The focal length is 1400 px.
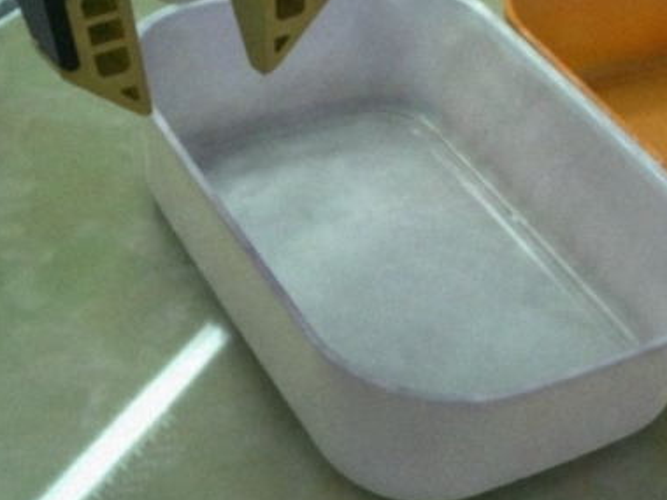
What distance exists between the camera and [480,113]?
0.607m

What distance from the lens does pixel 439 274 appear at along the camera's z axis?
56.0 cm

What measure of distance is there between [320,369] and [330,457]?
0.044 meters

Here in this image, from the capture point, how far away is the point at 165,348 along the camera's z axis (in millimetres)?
522

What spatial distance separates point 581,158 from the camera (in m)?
0.554

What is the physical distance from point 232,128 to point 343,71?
0.188 feet

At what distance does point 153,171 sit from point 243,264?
0.099 m

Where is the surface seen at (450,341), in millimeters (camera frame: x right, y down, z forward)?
(44, 35, 531)

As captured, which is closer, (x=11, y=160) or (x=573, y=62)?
(x=11, y=160)

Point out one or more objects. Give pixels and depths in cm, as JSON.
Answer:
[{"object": "white box", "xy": [485, 342], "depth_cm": 53.2}]

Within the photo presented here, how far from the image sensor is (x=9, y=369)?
507 mm

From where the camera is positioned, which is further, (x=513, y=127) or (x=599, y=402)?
(x=513, y=127)

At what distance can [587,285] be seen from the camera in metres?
0.559

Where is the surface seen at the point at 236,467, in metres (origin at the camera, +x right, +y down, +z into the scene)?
(-0.033, 0.074, 0.482)

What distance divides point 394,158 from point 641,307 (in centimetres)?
13.7

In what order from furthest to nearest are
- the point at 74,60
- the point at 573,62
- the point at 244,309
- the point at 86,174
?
the point at 573,62, the point at 86,174, the point at 244,309, the point at 74,60

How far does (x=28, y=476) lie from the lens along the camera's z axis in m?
0.472

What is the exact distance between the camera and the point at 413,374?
1.693 feet
